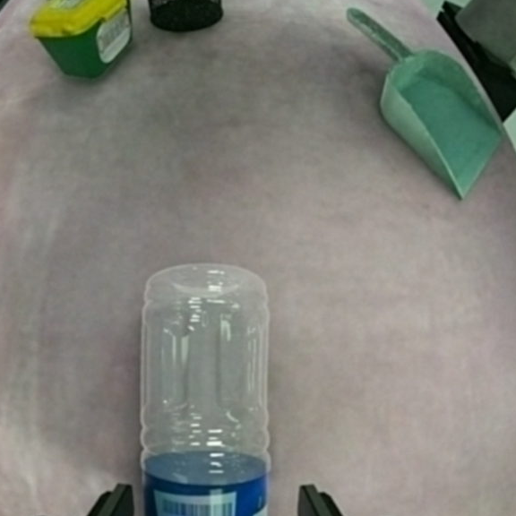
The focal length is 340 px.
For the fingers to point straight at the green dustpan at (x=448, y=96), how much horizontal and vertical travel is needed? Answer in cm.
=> 25 centimetres to the right and 32 centimetres up
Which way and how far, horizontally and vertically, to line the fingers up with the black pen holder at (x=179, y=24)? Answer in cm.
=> 4 centimetres to the left and 39 centimetres up
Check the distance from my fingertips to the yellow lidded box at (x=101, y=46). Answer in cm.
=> ~34 centimetres
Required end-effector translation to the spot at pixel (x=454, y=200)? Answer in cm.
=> 20 centimetres to the right, 19 centimetres up and 6 centimetres forward
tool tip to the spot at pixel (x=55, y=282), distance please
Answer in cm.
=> ~17 centimetres
